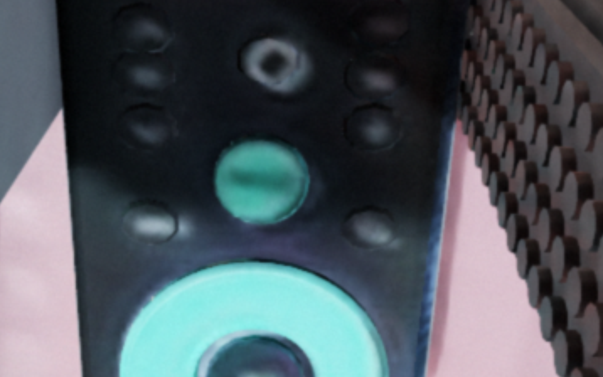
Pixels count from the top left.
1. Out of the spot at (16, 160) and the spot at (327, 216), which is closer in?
The spot at (16, 160)
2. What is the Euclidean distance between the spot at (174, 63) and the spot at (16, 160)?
Approx. 22 mm
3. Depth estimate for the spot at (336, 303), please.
Approx. 108 mm
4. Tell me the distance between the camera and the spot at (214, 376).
Approx. 112 mm
